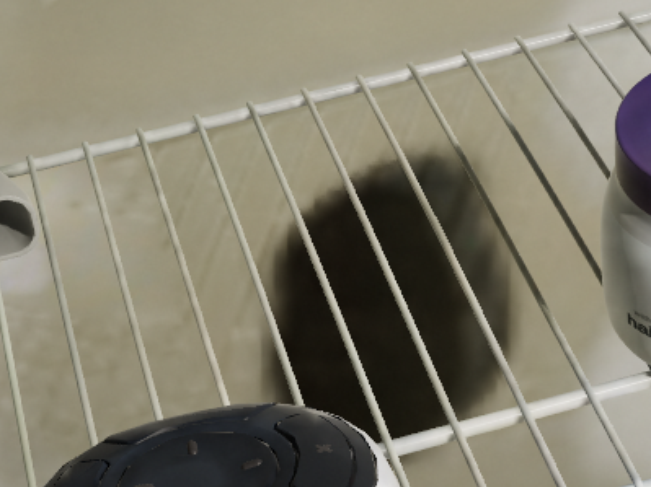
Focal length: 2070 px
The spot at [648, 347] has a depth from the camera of 73 centimetres.
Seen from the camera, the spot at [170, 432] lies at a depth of 41 centimetres.
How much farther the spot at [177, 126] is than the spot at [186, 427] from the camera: 52 centimetres.
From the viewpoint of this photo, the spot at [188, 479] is 39 centimetres away.
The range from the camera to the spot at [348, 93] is 94 centimetres.
